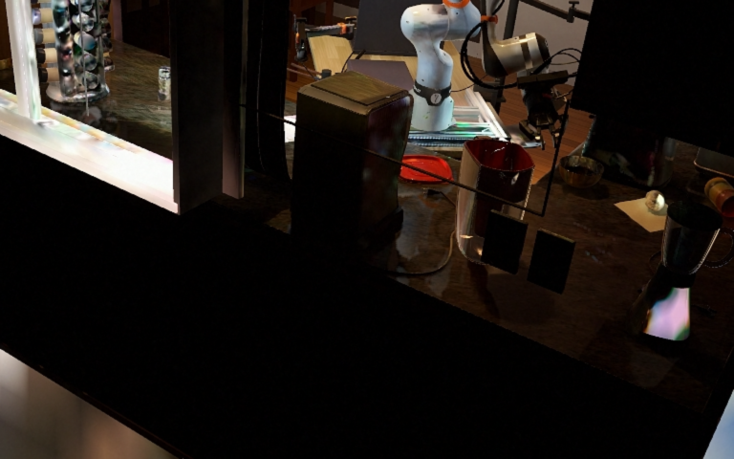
the metal bowl at pixel 590,175 camera range (m): 2.4
point 615,136 camera range (m): 2.4
the blender jug at pixel 681,232 camera range (m): 1.7
point 328,433 camera range (m): 2.3
point 172,413 camera range (m): 2.6
point 185,409 camera range (m): 2.6
farther target (point 6,186, point 217,101): point 6,186
point 78,90 depth (m): 2.6
